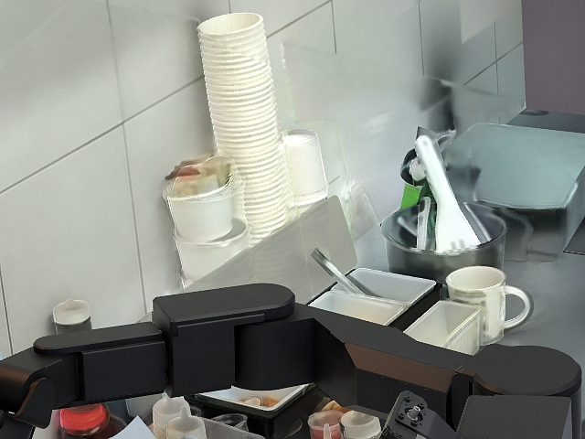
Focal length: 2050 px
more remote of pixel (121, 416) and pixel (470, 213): pixel (470, 213)
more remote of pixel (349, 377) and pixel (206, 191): pixel (206, 191)
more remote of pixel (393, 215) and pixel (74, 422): pixel (393, 215)
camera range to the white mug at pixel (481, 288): 10.3 feet
